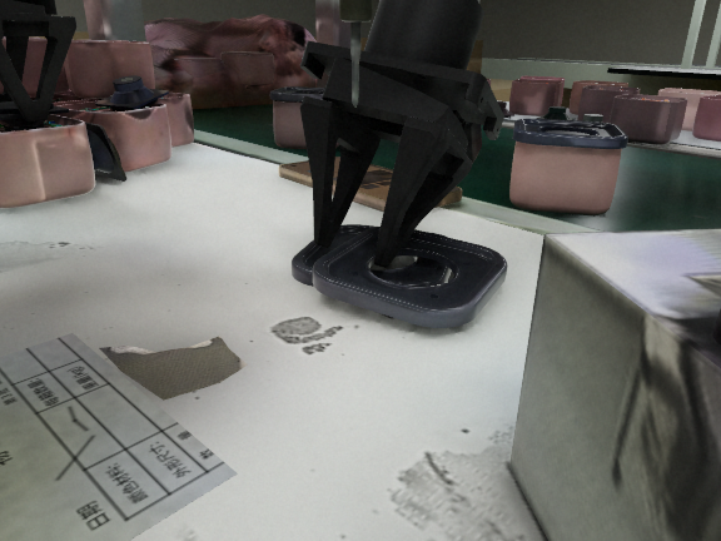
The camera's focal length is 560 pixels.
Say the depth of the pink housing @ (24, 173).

about 16.6 in

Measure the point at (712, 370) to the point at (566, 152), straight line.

about 15.0 in

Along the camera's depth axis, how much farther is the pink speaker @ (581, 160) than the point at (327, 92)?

about 5.8 in

